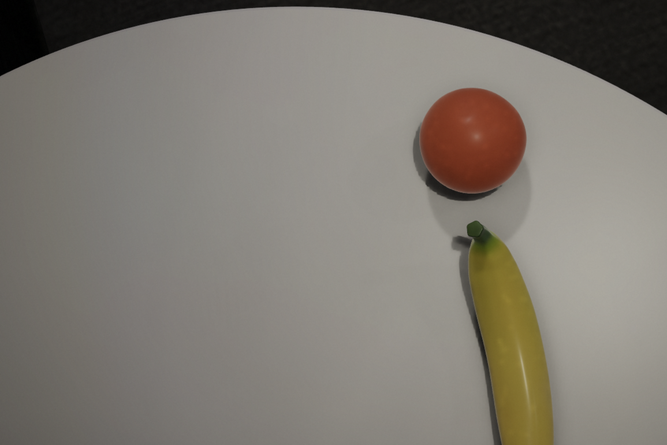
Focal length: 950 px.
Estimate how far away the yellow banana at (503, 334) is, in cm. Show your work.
Real size ≈ 3.8 cm
Opposite edges: (482, 339), (539, 327)
Size in the image = √((539 − 482)² + (339 − 327)²) = 58 px
Distance from the camera = focal length × real size ÷ size in the image = 950 × 3.8 ÷ 58 = 62.2 cm
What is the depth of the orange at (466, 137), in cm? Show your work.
Real size ≈ 7.1 cm
Opposite edges: (424, 116), (519, 164)
Size in the image = √((519 − 424)² + (164 − 116)²) = 106 px
Distance from the camera = focal length × real size ÷ size in the image = 950 × 7.1 ÷ 106 = 63.6 cm
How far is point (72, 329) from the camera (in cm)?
69.7
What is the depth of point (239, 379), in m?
0.676
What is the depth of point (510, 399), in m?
0.615
